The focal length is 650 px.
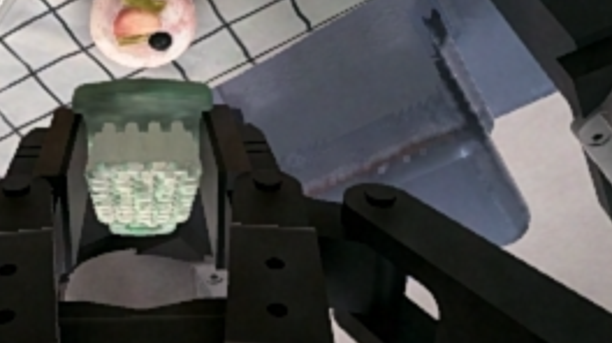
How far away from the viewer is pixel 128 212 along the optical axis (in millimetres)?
180

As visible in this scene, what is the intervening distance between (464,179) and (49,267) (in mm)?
531

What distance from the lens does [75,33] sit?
0.421 metres

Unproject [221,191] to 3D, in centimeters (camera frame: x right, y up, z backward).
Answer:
(-1.7, -0.4, -12.4)

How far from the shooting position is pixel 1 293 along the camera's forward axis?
76 mm

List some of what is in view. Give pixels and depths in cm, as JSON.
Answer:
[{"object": "green brush", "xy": [142, 161], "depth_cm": 14.2}]

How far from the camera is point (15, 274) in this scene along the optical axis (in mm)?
79

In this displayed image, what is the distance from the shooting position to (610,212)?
65.2cm

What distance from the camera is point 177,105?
0.467 ft

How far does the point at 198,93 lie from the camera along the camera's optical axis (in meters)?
0.140

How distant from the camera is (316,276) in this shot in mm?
87

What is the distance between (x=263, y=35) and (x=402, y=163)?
17.9 centimetres

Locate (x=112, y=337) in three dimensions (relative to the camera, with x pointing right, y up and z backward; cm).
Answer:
(-2.4, -2.1, -8.1)
